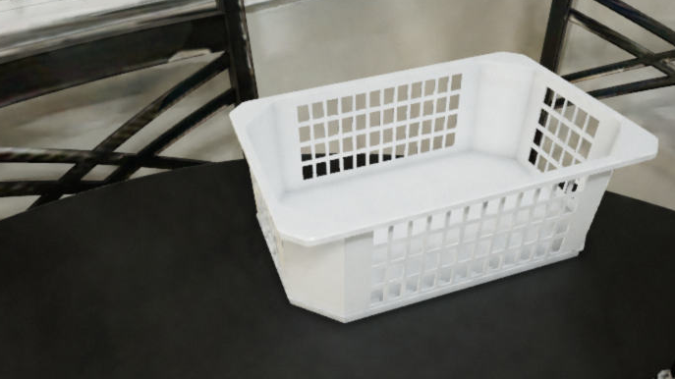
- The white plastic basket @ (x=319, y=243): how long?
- Based on the photo, the length of the white plastic basket @ (x=319, y=243) is estimated at 12 inches.
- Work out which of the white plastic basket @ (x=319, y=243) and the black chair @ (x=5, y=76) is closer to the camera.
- When the white plastic basket @ (x=319, y=243) and the black chair @ (x=5, y=76) are compared by distance to the camera, the closer is the white plastic basket.
